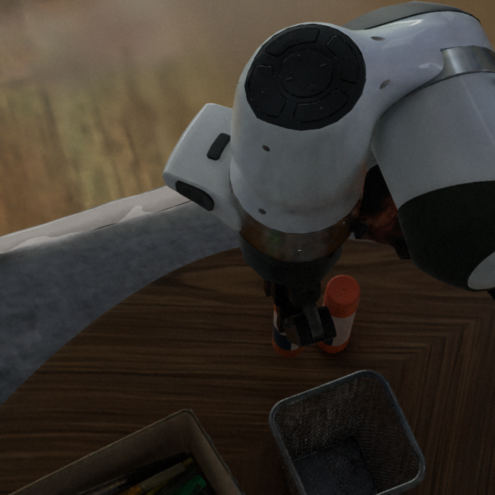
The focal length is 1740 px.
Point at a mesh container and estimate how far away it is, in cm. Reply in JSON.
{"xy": [345, 453], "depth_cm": 141.7}
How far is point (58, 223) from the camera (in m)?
2.099
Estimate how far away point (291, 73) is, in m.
1.017
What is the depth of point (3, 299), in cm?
198.3
